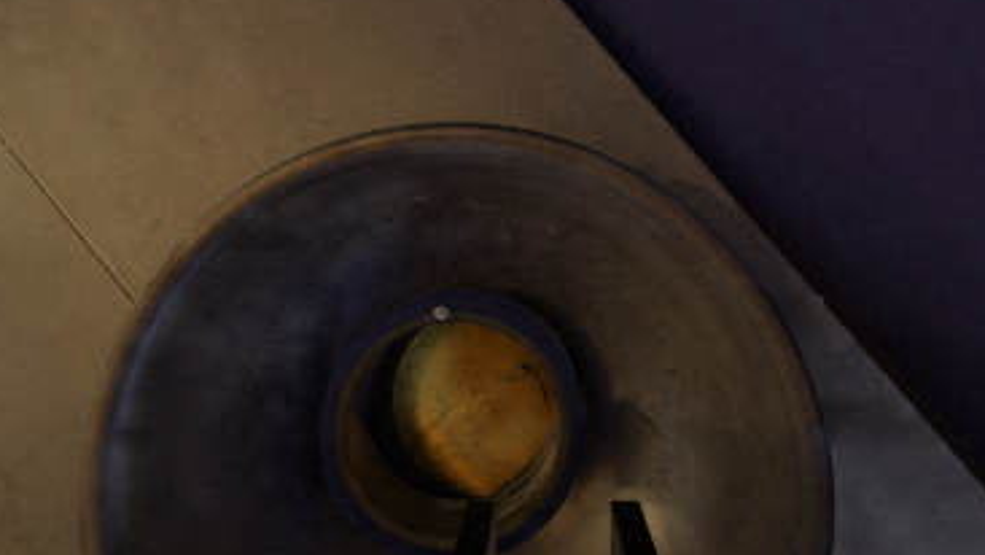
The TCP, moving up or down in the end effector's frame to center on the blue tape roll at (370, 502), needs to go 1.8 cm down.
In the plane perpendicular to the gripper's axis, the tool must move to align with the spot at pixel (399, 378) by 6.2 cm left and 1.6 cm up.
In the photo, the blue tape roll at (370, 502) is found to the left of the gripper.
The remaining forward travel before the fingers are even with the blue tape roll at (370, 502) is 4.9 cm.
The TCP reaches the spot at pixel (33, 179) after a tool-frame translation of 22.3 cm left, 10.0 cm up and 8.4 cm forward.
